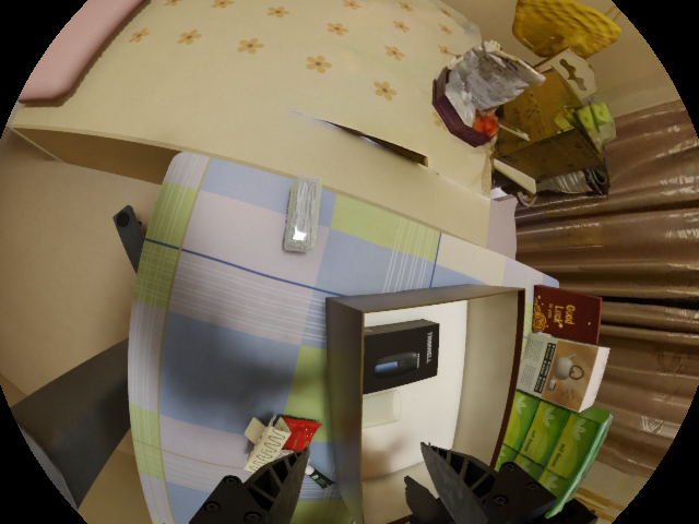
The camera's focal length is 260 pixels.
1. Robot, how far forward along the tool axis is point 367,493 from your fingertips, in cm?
20.8 centimetres.
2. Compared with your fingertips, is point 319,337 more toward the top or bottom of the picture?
Top.
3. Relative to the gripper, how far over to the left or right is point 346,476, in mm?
Left: 13 millimetres.
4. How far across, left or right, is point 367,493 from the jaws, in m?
Right: 0.020 metres.
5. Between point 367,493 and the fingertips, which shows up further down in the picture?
Point 367,493.
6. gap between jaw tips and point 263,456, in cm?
20.3 centimetres.
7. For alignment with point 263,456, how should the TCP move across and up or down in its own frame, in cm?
Left: 11.2 centimetres and down: 11.3 centimetres.
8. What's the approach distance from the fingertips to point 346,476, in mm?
151 millimetres.
